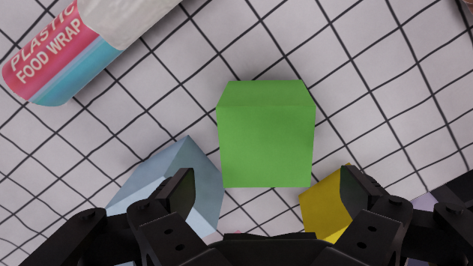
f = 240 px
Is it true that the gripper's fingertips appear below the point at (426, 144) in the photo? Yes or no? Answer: Yes.
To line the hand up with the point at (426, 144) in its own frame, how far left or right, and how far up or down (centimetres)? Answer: 17.0 centimetres right; 1.4 centimetres down.
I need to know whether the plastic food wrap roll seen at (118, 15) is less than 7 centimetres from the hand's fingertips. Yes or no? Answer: No.
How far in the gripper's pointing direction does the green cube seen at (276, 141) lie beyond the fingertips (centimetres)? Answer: 3.3 centimetres.
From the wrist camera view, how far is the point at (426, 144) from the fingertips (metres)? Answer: 0.203 metres.
